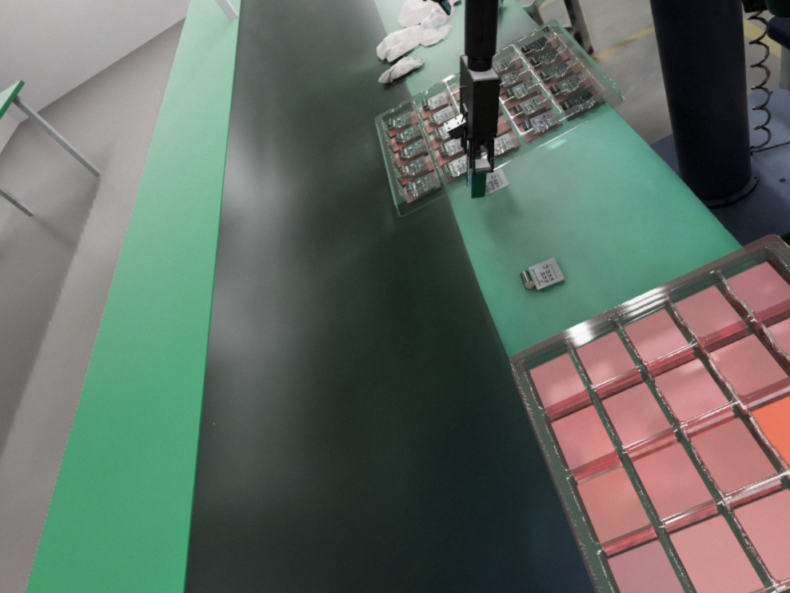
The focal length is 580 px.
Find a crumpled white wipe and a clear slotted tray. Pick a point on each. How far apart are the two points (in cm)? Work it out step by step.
Crumpled white wipe: pixel (394, 40), depth ≈ 161.3 cm
Clear slotted tray: pixel (578, 58), depth ≈ 116.2 cm
Offset across the image ≈ 47.4 cm
Depth offset = 161.3 − 116.2 = 45.1 cm
Straight-line distance = √(offset across the image² + depth offset²) = √(47.4² + 45.1²) = 65.4 cm
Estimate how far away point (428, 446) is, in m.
0.809
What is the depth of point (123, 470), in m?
1.053
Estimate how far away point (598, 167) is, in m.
0.991
